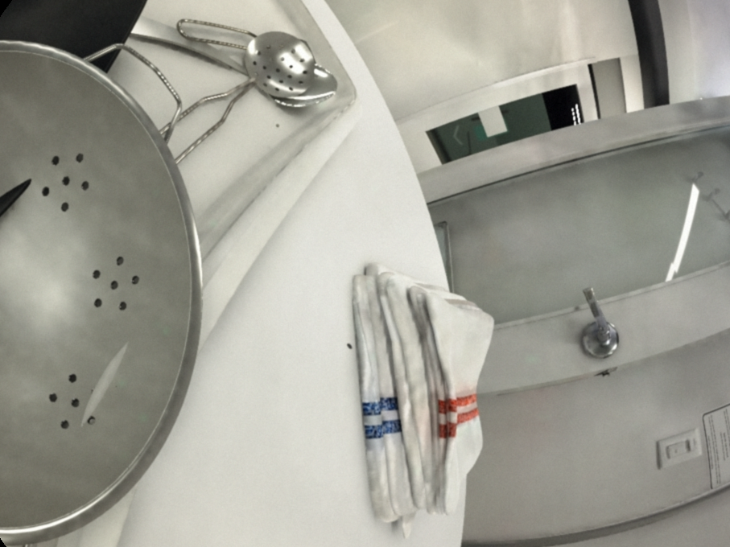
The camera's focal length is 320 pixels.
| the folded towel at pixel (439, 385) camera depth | 17.1 cm |
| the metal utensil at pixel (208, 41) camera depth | 11.8 cm |
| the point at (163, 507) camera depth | 6.9 cm |
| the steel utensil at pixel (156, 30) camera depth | 9.3 cm |
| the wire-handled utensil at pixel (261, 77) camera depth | 16.0 cm |
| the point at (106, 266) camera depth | 6.6 cm |
